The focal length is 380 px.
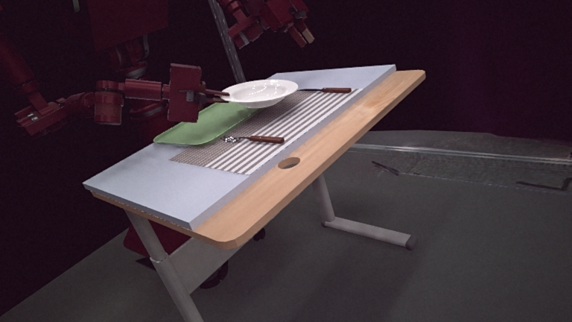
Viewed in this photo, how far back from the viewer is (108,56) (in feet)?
4.185

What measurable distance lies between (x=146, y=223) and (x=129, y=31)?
63.7 centimetres

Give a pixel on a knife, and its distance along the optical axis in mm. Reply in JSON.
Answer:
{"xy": [334, 90], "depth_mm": 1066}

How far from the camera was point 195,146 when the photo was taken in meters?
0.992

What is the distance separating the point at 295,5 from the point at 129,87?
21.19 inches

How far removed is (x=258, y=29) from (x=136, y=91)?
1.950 feet

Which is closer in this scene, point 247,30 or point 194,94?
point 194,94

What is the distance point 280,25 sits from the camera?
1.099 metres

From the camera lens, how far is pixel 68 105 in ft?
3.368

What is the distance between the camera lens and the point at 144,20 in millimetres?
1261

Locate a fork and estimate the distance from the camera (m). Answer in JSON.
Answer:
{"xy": [254, 138], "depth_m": 0.904}

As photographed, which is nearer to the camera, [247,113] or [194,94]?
[194,94]

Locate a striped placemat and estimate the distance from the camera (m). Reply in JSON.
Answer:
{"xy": [219, 153], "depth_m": 0.918}

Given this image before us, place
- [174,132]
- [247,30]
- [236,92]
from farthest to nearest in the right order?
[247,30], [174,132], [236,92]

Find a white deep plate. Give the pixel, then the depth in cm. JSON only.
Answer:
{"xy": [264, 95], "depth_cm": 110.2}

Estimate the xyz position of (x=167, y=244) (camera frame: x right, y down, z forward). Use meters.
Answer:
(-0.457, 0.322, 1.477)

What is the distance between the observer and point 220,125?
1097mm

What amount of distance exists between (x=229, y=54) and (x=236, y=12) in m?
1.080

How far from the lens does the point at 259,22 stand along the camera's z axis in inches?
54.25

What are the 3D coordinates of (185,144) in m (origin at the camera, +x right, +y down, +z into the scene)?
(-0.262, -0.044, 1.006)

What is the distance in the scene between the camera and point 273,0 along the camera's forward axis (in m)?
1.097
